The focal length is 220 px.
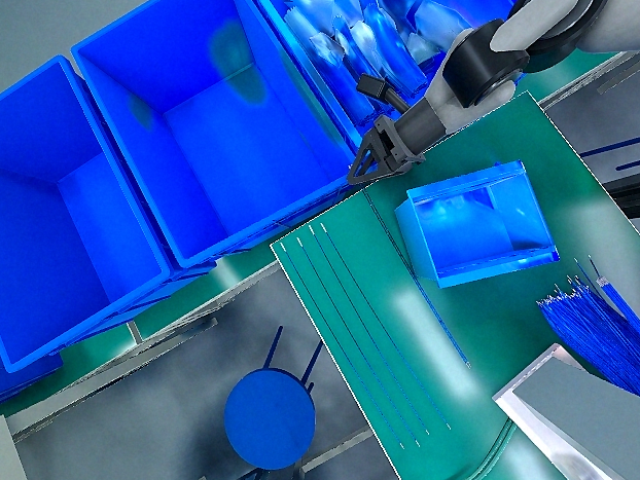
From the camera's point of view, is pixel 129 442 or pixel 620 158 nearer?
pixel 620 158

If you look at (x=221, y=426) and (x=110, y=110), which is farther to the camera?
(x=221, y=426)

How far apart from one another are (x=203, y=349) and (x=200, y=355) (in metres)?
0.033

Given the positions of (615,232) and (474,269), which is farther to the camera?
(615,232)

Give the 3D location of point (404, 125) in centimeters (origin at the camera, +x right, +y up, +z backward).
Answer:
(11.0, 14.7, -28.5)

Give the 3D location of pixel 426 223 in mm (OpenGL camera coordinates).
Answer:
(173, 27, -357)

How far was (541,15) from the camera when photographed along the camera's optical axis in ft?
0.596

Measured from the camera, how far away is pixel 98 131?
0.481 metres

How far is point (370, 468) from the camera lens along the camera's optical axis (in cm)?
109.4

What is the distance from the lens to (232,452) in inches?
45.56

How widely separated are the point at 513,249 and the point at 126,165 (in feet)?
2.608

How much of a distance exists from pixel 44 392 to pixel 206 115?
102.4 centimetres

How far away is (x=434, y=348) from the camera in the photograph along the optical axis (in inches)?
13.56

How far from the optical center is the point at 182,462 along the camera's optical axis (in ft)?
3.857

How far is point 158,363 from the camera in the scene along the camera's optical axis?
4.034 feet

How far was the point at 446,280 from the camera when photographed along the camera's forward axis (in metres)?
0.275

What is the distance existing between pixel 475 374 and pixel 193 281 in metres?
0.719
